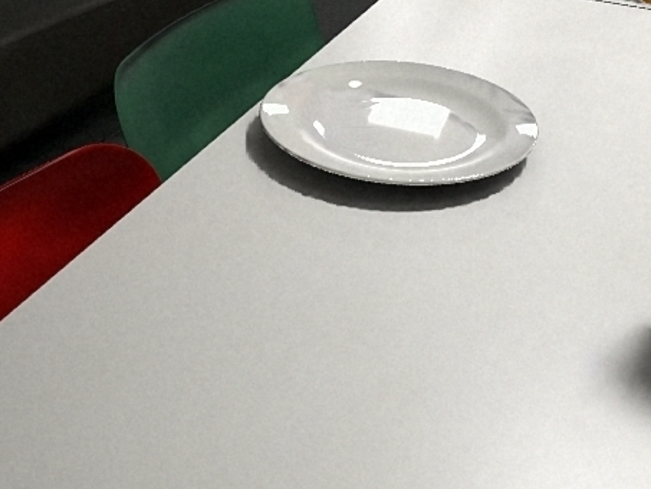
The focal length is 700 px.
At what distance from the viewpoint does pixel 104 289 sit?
19.43 inches

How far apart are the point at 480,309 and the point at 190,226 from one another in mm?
225

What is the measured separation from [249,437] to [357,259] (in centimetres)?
16.5

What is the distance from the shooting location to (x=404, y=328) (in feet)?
1.492

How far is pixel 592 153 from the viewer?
0.650 meters

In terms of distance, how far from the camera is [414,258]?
0.516m

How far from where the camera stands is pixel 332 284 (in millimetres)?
493

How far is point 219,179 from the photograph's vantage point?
607 millimetres

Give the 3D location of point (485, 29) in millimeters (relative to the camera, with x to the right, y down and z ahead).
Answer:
(222, -301, 944)

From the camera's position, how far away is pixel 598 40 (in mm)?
923

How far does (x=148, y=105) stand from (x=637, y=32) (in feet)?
2.250

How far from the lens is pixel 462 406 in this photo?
40.1 cm

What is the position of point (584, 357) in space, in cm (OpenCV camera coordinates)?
(16.4, 7.2, 42.8)

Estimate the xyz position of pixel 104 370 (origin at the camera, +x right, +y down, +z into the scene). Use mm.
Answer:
(-119, 69, 436)

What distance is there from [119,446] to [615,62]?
74.7 cm

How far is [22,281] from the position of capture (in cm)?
56.2

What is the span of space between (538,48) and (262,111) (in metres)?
0.433
